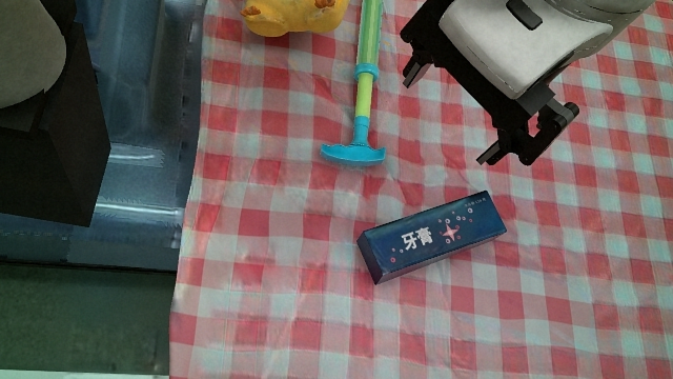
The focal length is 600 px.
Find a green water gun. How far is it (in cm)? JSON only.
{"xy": [367, 36], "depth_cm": 74.6}
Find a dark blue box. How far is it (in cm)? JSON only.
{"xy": [431, 243], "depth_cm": 65.3}
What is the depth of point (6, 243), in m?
1.01
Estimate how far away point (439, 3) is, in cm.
35.9
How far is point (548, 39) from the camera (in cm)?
32.9
